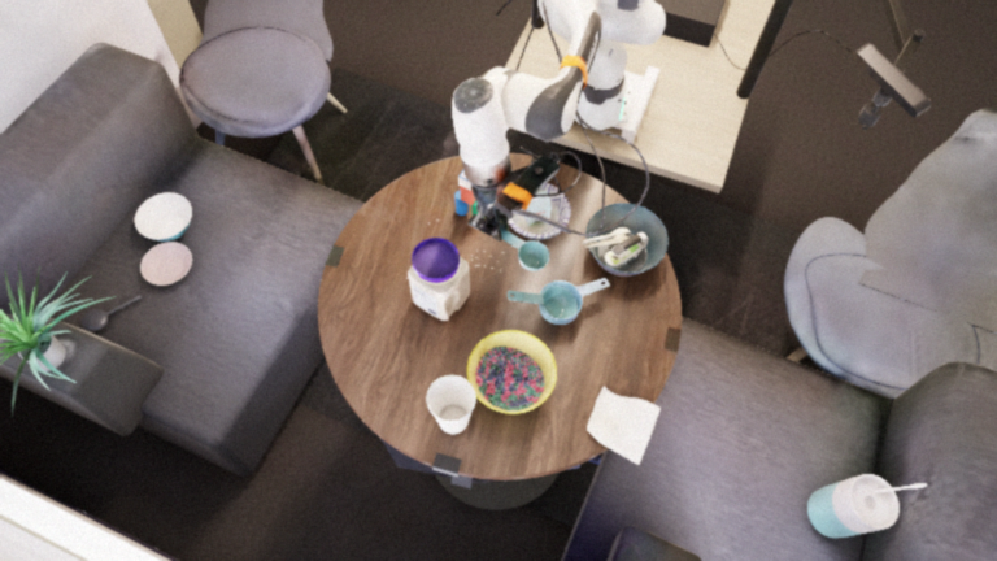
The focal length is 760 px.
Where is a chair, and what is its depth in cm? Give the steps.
Location: (248, 88)
Opposite edges: (191, 53), (333, 96)
Apparent size = sqrt((333 - 191)**2 + (96 - 53)**2) = 148 px
Physical size ~ 56.1 cm
Distance from the camera = focal length * physical size / apparent size = 760 * 56.1 / 148 = 288.1 cm
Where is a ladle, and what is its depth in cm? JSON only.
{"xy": [99, 321], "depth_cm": 226.2}
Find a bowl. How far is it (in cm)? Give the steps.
Location: (160, 221)
Opposite edges: (135, 216), (191, 216)
Apparent size = 191 - 135 = 56 px
Physical size ~ 16.8 cm
Distance from the camera = focal length * physical size / apparent size = 760 * 16.8 / 56 = 228.0 cm
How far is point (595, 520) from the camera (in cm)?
203.8
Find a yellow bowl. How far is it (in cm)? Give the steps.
Location: (549, 372)
Opposite edges: (467, 372), (556, 372)
Apparent size = 556 - 467 = 89 px
Physical size ~ 17.5 cm
Distance from the camera = focal length * physical size / apparent size = 760 * 17.5 / 89 = 149.4 cm
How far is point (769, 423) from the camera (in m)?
2.178
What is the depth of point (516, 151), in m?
3.163
